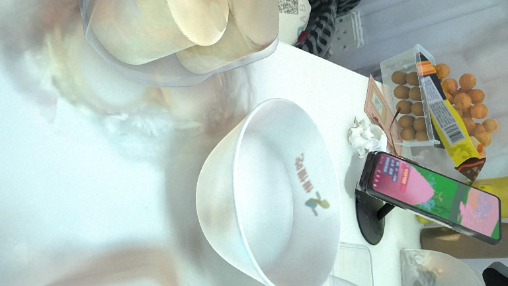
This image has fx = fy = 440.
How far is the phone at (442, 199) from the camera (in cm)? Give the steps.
Real span ≈ 16.5 cm
Endpoints: (371, 170), (501, 223)
Span in the image = √((501 - 371)² + (223 - 170)²) = 140 px
Distance = focal length × real span / span in the image = 440 × 16.5 / 140 = 51.9 cm
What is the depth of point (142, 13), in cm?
27.1
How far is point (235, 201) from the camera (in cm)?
26.8
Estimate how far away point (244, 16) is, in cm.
32.6
